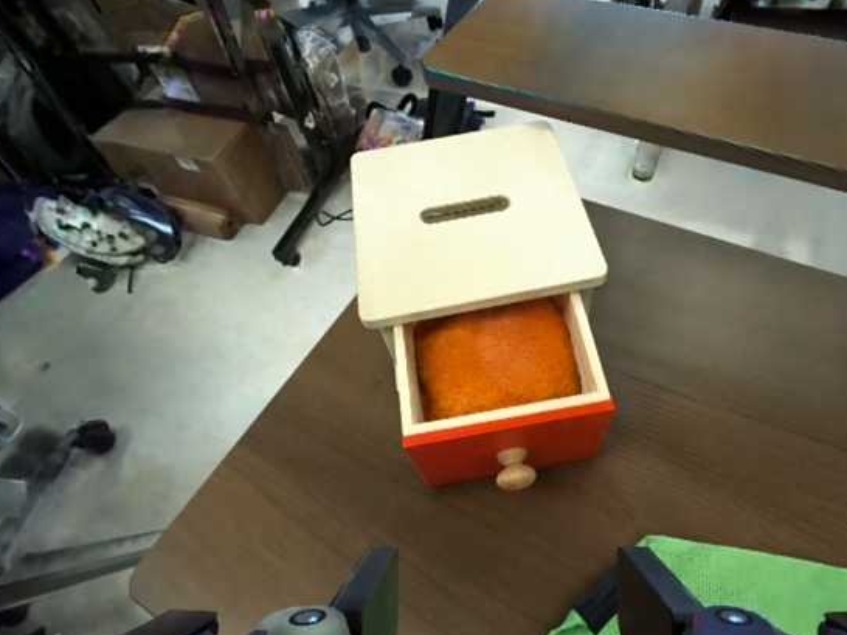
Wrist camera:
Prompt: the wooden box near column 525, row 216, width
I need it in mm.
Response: 134

